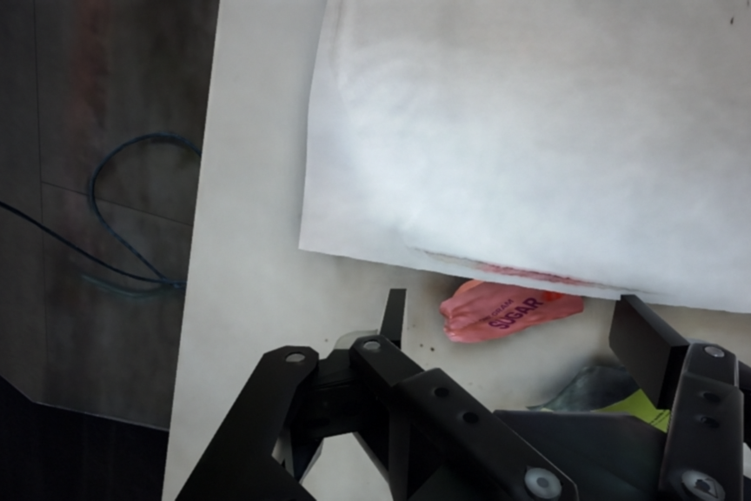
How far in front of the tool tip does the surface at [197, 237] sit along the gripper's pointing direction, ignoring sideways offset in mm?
8 millimetres more.

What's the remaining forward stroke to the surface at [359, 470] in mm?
I'd say 24 millimetres.

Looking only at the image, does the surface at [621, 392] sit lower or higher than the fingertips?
In the image, the surface at [621, 392] appears lower than the fingertips.

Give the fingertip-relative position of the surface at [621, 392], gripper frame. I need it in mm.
About 58 millimetres right, 51 millimetres down and 13 millimetres forward.

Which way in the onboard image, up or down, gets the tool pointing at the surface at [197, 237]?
Should be up.

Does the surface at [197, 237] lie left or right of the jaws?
The answer is left.

